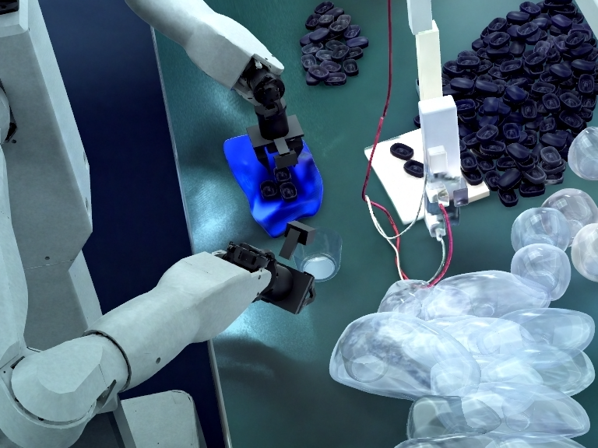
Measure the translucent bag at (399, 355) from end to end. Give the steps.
Actual size ≈ 25.7 cm
Endpoints: (336, 344), (481, 370)
Apparent size = √((481 − 336)² + (370 − 344)²) = 147 px
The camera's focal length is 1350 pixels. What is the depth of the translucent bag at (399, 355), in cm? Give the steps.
Depth = focal length × actual size / apparent size = 1350 × 25.7 / 147 = 236.0 cm
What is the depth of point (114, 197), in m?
3.922
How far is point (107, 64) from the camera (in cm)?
440.7
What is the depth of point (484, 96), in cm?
283.5
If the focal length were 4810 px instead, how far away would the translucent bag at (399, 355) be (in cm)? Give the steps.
Depth = focal length × actual size / apparent size = 4810 × 25.7 / 147 = 840.9 cm
